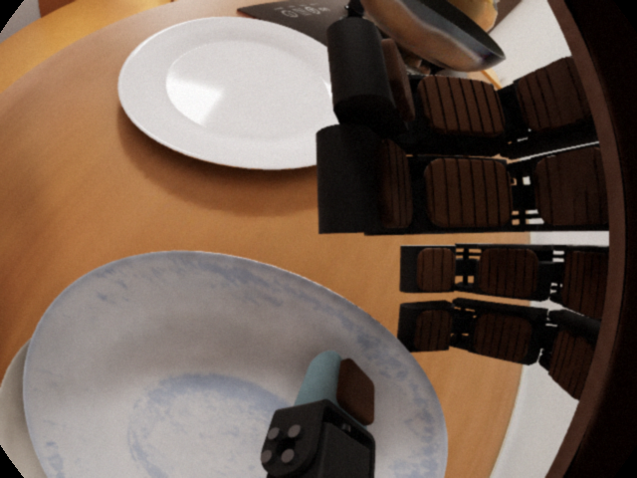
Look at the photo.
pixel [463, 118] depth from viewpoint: 56 millimetres.
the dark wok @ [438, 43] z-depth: 243 millimetres.
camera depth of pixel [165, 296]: 90 millimetres.
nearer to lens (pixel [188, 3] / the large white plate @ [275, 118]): The large white plate @ [275, 118].
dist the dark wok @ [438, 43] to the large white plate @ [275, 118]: 240 millimetres.
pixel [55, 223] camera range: 112 millimetres.
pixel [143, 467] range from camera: 77 millimetres.
